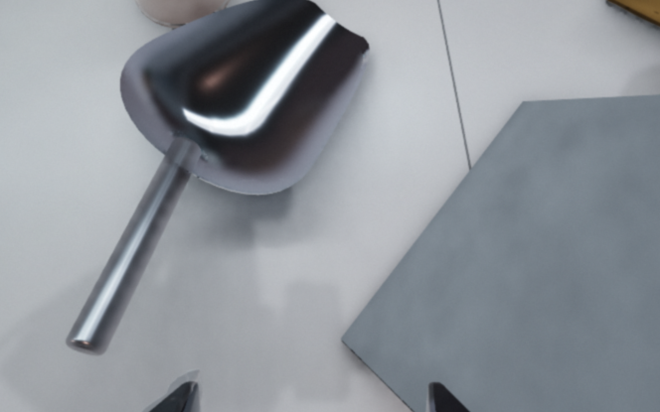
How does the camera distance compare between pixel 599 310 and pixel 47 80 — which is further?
pixel 47 80

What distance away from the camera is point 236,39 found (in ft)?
0.993

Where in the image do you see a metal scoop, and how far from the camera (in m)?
[236, 102], 0.305 m

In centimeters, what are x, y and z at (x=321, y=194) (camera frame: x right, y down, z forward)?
(-0.5, -0.8, 29.0)

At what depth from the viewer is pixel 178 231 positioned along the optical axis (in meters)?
0.288

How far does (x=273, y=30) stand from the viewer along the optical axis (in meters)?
0.310

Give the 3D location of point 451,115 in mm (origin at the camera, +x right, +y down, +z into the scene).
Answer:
(82, -61, 298)

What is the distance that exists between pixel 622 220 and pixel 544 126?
0.092 m

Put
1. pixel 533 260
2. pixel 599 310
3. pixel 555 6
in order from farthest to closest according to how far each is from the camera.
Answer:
pixel 555 6, pixel 533 260, pixel 599 310

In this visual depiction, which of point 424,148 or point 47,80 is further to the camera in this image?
point 47,80

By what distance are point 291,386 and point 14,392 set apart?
0.164 metres

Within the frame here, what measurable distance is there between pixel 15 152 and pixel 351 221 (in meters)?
0.230

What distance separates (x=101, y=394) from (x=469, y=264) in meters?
0.224

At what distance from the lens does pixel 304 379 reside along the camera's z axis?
265 mm

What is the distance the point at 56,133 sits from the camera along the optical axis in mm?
307

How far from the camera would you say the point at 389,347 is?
234 millimetres

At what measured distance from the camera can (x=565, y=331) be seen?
0.574 ft

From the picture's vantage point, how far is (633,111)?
223 mm
